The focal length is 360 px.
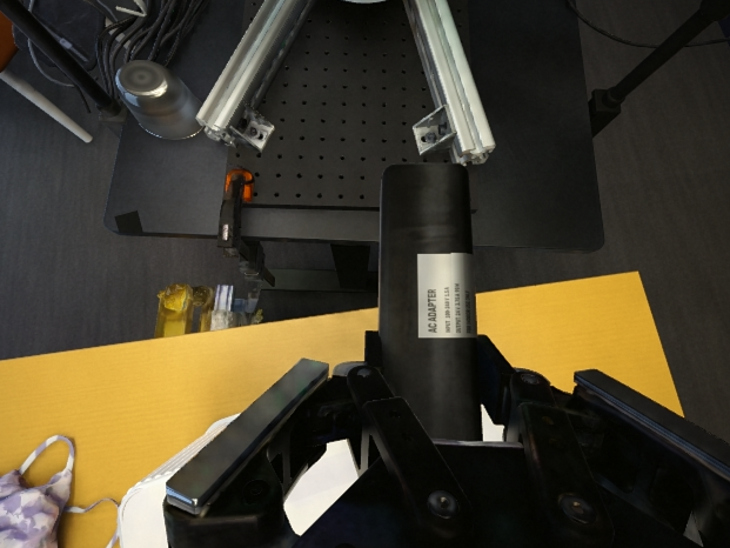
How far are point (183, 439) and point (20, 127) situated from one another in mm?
1522

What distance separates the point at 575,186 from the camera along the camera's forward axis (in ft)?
1.48

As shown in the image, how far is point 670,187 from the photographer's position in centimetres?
128.7

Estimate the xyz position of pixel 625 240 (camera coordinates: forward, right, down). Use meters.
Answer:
(1.235, 0.895, -0.114)

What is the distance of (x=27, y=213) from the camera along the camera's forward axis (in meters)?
1.18

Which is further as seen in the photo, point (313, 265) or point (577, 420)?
point (313, 265)

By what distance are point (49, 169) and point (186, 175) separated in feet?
3.91

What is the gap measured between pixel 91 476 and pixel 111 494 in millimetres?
28

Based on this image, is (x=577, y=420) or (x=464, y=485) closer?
(x=464, y=485)

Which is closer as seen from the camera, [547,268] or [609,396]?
[609,396]

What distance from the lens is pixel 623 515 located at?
0.244 ft

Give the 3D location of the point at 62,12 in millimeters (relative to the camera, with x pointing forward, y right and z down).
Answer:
(468, -399, -345)

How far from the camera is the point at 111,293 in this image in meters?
1.13

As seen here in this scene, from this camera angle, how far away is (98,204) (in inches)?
47.16

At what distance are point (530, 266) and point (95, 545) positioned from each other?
4.008ft

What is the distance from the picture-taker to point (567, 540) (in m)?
0.06

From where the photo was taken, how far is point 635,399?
106 millimetres
